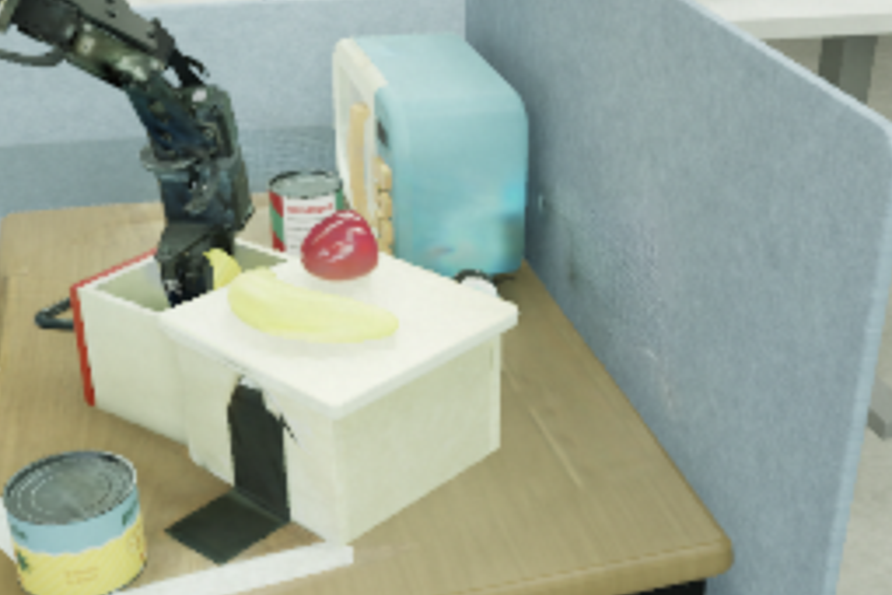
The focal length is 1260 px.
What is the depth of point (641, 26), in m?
0.762
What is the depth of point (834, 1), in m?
1.670
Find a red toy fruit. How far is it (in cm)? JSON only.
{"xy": [344, 250], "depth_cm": 74.1}
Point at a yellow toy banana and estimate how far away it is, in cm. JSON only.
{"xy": [288, 302], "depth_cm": 68.0}
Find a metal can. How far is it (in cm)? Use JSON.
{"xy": [89, 516], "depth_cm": 63.0}
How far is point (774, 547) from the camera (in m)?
0.679
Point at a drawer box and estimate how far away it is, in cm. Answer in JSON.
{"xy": [274, 411], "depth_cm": 68.8}
